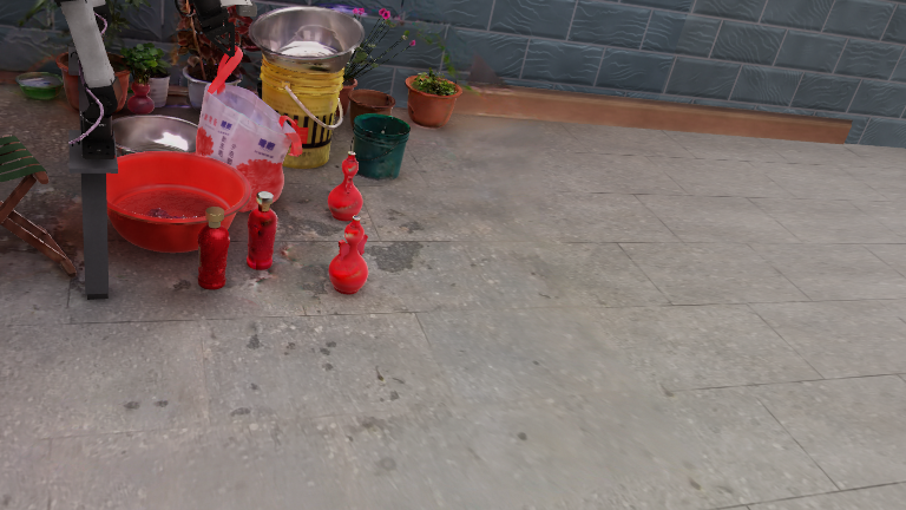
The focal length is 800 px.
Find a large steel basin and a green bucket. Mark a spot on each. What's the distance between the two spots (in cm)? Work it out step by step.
Large steel basin: pixel (314, 48), depth ≈ 302.9 cm
Green bucket: pixel (385, 154), depth ≈ 296.7 cm
Difference across the image ≈ 49.1 cm
Depth difference = 302.9 − 296.7 = 6.2 cm
Total distance = √(difference across the image² + depth difference²) = √(49.1² + 6.2²) = 49.5 cm
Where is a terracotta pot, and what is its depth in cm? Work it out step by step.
Location: (431, 102)
Opposite edges: (415, 123), (440, 73)
Span in the image = √((440 − 415)² + (123 − 73)²) = 56 px
Real span ≈ 25.0 cm
Depth = focal length × real span ÷ span in the image = 800 × 25.0 ÷ 56 = 357.1 cm
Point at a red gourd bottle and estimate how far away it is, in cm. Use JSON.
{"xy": [349, 267], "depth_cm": 228.3}
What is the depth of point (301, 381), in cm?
197.1
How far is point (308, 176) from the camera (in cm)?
294.7
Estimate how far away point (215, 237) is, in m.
2.145
